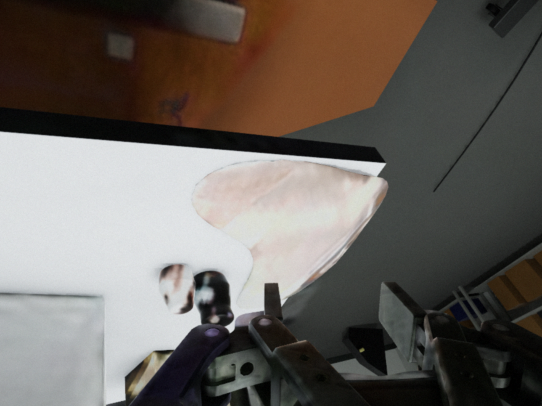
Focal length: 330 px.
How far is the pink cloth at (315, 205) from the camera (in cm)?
41.1
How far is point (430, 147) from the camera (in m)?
1.45
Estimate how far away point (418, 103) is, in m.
1.22
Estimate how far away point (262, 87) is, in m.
0.97
